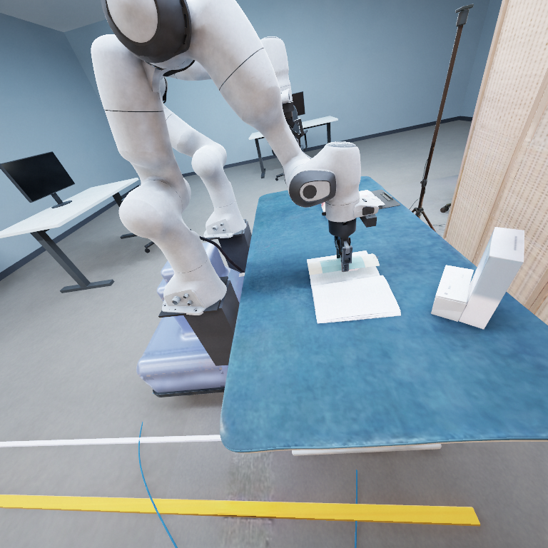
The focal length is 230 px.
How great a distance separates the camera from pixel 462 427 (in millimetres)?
380

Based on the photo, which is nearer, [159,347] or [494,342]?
[494,342]

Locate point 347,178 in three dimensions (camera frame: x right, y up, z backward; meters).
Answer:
(0.168, 0.221, -0.521)

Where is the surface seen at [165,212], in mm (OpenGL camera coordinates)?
(-246, 140, -515)

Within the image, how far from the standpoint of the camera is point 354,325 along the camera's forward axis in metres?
0.578

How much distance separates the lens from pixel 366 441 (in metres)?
0.390

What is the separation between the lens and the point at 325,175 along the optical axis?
512 mm

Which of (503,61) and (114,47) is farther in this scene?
(503,61)

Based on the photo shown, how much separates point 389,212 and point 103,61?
101.4 centimetres

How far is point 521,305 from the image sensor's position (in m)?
0.534

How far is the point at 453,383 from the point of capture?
1.425 ft

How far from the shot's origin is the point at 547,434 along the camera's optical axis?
1.163ft

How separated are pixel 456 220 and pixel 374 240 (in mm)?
1331

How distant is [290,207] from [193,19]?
3.041 ft

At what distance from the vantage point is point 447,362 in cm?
46.7

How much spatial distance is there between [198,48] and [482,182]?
66.59 inches

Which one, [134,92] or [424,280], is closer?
[134,92]
